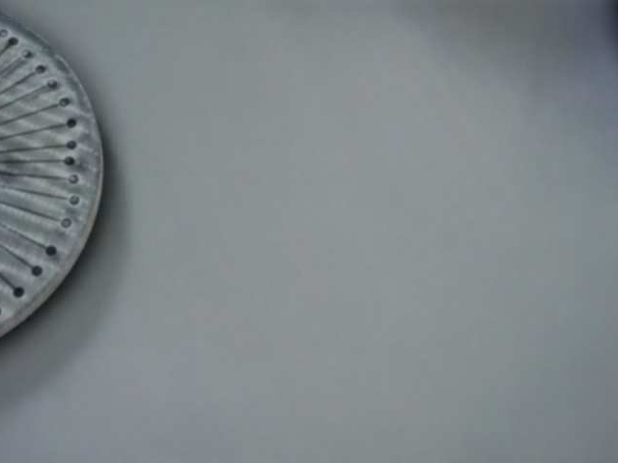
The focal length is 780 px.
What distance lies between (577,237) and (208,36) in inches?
4.82

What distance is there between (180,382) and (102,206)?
0.167ft

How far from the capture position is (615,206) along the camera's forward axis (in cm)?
22.9

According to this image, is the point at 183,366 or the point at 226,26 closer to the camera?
the point at 183,366

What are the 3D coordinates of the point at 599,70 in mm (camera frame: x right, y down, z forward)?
(92, -51, 244)

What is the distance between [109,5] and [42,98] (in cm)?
3.9

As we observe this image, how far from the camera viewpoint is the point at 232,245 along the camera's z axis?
0.209 meters

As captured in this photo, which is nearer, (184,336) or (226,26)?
(184,336)

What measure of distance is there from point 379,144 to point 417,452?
86 mm

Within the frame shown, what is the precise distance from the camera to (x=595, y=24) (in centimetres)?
25.0

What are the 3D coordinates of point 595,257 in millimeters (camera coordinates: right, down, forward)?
(82, 7, 223)

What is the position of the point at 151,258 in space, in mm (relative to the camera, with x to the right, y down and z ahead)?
(-41, 7, 205)

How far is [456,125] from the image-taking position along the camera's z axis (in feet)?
0.757

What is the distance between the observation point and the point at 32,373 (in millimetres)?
192

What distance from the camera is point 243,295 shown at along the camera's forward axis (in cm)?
20.5

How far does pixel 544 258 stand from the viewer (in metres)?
0.221

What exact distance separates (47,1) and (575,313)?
0.174m

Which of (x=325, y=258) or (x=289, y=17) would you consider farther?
(x=289, y=17)

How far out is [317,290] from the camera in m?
0.208

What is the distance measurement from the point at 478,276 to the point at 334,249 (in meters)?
0.041

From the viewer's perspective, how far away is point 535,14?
248 mm
